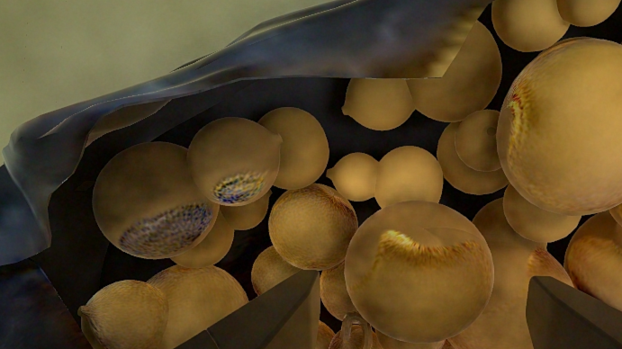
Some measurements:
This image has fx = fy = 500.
How far away from the viewer does the gourd located at (391, 281) sit? -> 4.2 inches
Find the distance between the surface at (458, 102) and the camera. -> 4.8 inches
Along the viewing direction, how far away is the surface at (379, 189)? -> 5.3 inches
How far do you reckon the gourd located at (391, 281) is from the surface at (458, 102)? -> 1.9 inches
Find the distance between the surface at (382, 174) and the camera. -> 5.3 inches
Which is closer to where the photo was taken from, the surface at (436, 310) or the surface at (152, 325)? -> The surface at (436, 310)
